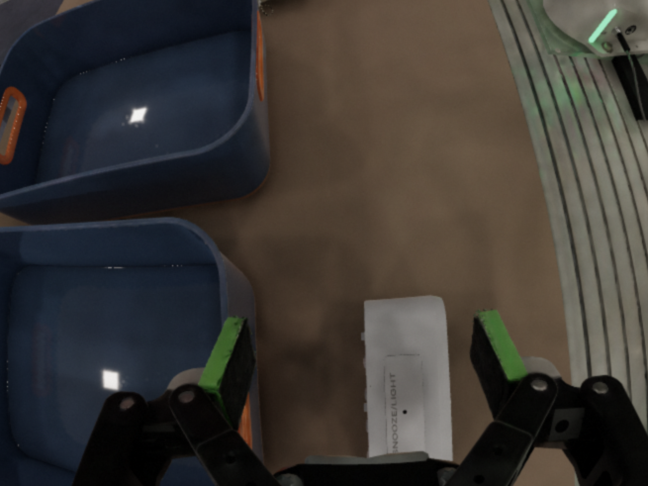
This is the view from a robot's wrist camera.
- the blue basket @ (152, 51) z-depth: 14.3 in.
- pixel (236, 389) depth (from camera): 5.0 in.
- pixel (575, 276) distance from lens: 16.2 in.
